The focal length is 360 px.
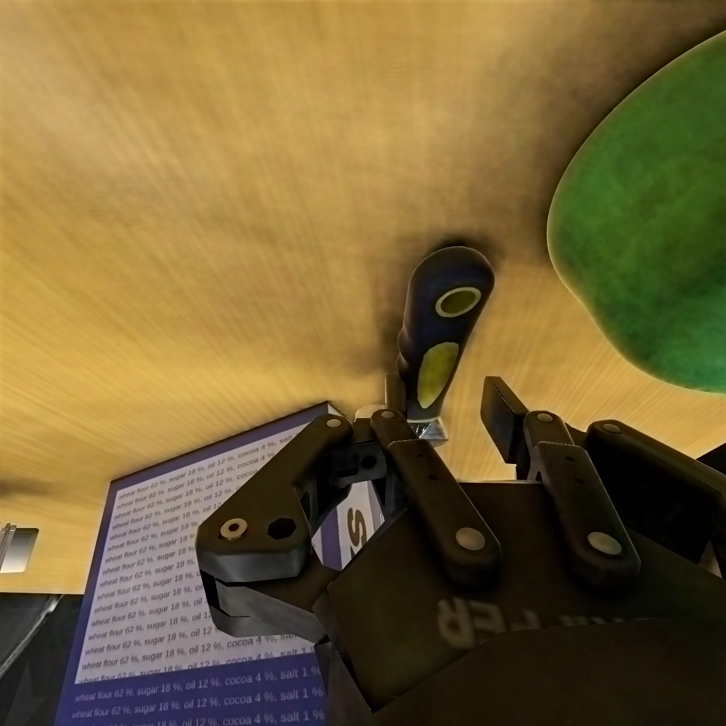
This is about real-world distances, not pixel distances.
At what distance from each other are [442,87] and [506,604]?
0.11 meters

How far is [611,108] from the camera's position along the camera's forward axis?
0.09 metres

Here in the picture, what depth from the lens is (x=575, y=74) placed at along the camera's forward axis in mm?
85

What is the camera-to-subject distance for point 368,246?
0.12 metres

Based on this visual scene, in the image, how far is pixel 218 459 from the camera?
0.21m

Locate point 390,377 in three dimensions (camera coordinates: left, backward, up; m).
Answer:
(-0.012, -0.161, -0.006)

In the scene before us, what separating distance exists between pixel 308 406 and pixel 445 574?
13.6cm

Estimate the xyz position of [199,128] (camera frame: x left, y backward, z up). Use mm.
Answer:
(38, -83, 54)

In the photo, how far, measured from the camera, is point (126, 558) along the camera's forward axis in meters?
0.20

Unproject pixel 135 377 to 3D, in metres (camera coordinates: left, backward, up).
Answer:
(0.097, -0.155, -0.006)

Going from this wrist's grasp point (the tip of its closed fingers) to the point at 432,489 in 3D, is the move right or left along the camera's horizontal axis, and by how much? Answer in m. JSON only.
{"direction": "left", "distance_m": 0.021}

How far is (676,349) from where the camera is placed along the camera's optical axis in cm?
8.2

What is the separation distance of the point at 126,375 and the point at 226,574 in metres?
0.11

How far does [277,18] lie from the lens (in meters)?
0.07

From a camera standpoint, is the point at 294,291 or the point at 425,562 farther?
the point at 294,291

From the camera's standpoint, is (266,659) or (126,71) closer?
(126,71)

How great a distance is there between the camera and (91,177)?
88mm

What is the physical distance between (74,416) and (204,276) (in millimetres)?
115

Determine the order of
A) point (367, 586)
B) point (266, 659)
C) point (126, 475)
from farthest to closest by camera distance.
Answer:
point (126, 475), point (266, 659), point (367, 586)

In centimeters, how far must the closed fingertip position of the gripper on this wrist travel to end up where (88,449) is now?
19.4

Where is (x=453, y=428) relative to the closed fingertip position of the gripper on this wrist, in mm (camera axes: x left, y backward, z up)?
(-26, -81, -32)

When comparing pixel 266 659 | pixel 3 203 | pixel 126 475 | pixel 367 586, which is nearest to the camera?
pixel 367 586

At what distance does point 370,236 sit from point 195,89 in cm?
5.6

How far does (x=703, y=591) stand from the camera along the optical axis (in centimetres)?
6.7

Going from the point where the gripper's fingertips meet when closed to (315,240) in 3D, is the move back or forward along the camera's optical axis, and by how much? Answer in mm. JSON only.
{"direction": "back", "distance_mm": 58}

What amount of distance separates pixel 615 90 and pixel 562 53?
0.063 feet

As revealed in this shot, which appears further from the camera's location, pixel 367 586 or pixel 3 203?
pixel 3 203
